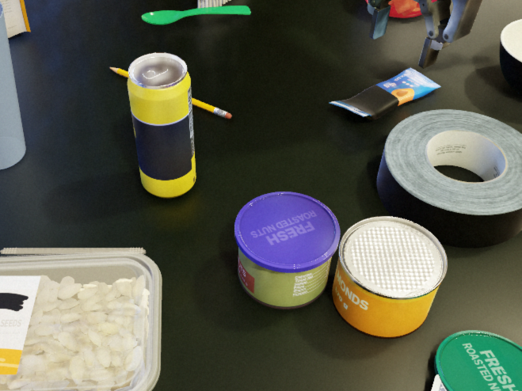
(1) Confirm or deny: the orange can at <387, 278> is wider than 0.1 m.
Solution: no
(2) Confirm or deny: the yellow drink can at <172, 114> is wider than 0.09 m.
Solution: no
(3) How much does the yellow drink can at <172, 114> measure along its longest side? Give it in metres.
Solution: I make the yellow drink can at <172, 114> about 0.148 m.
